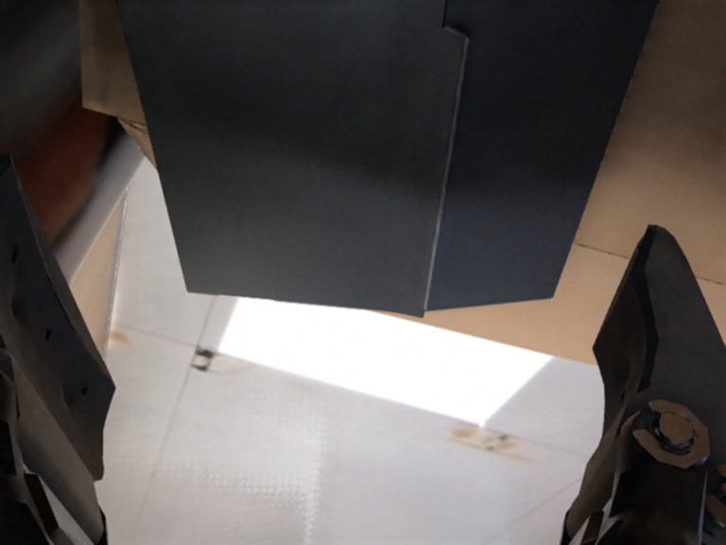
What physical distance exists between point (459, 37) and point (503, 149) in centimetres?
2.7

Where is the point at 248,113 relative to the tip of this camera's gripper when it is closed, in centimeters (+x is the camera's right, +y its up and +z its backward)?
(-1.8, 1.4, 0.7)

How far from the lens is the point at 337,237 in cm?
14.4

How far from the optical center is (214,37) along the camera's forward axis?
0.113m

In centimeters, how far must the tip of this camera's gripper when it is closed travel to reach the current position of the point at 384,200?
0.9

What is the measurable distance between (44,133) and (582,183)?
11.8 centimetres

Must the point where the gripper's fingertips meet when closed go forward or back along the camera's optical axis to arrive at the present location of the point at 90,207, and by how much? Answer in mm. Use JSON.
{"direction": "forward", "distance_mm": 31}

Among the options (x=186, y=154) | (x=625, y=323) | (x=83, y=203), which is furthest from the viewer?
(x=83, y=203)

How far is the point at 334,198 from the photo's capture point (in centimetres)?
13.6

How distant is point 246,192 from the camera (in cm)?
13.7

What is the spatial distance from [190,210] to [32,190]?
3.6 cm

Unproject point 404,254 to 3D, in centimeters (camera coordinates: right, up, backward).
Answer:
(0.9, 0.4, -14.6)

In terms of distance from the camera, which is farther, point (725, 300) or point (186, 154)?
point (725, 300)

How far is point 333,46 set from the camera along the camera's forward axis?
11.2cm

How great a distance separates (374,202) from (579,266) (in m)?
0.061

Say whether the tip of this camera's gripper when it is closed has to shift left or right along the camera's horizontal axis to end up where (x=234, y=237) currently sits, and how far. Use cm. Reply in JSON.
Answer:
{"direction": "left", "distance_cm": 2.5}

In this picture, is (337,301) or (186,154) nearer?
(186,154)

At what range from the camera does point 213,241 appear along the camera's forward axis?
0.488 ft

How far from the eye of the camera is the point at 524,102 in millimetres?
121

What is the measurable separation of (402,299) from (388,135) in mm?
45

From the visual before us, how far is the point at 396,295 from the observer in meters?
0.156

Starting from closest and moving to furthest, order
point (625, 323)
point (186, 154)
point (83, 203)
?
1. point (625, 323)
2. point (186, 154)
3. point (83, 203)

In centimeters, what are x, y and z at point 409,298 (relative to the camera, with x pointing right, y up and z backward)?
(1.1, -0.6, -15.5)

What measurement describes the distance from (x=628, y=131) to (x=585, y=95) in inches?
0.69

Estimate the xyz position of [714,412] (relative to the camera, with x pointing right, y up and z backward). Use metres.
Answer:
(0.047, -0.019, -0.092)

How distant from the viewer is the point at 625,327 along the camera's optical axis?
0.109 meters

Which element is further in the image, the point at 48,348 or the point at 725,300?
the point at 725,300
